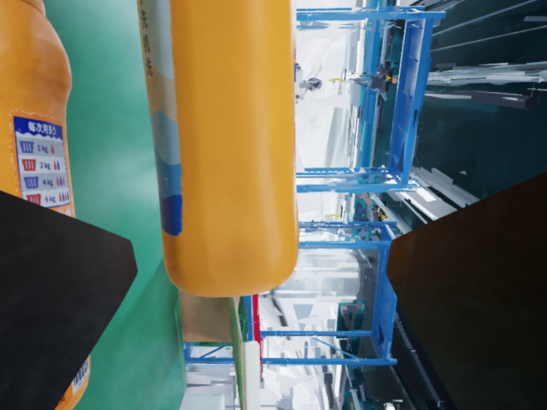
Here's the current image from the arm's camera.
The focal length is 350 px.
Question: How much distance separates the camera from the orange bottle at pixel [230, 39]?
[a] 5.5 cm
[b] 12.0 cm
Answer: [b]

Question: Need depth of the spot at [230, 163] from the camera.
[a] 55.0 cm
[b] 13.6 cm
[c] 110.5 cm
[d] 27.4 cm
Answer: [b]

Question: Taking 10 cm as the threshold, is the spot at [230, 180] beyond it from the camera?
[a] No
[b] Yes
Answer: [b]

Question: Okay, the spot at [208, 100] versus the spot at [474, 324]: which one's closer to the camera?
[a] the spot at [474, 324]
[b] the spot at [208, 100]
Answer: [a]

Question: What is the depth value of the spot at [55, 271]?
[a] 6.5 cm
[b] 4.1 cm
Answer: [a]

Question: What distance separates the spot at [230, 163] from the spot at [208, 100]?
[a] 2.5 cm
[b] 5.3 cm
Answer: [a]

